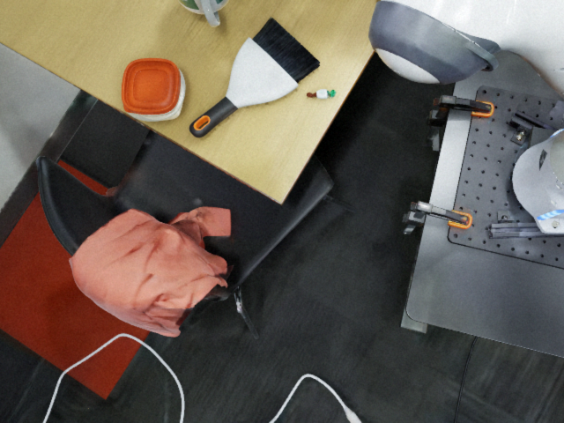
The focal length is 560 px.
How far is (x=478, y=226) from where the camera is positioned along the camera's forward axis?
996mm

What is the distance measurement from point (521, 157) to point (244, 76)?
1.816 ft

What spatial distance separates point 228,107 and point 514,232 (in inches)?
23.36

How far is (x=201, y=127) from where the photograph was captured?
1163 millimetres

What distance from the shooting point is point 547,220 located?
3.093 ft

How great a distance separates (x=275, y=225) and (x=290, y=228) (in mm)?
39

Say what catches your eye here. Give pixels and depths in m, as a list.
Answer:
- red lid (142, 77): 1.107 m
- coral cloth (153, 253): 1.075 m
- clear plastic container (172, 115): 1.103 m

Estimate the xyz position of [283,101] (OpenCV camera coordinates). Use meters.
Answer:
(0.003, -0.225, 1.153)

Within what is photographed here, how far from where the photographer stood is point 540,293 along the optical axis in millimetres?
975

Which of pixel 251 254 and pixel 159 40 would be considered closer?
pixel 159 40

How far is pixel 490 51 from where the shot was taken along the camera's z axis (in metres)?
0.48

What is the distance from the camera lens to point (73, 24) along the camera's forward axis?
4.052 ft

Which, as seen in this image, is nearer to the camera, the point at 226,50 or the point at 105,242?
the point at 105,242

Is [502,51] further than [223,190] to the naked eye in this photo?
No

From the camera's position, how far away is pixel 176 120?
1171mm

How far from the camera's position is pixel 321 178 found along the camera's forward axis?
1365 millimetres

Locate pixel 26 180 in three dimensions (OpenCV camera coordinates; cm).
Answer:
(-84.1, -10.3, 189.3)

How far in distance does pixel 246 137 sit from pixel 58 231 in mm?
401
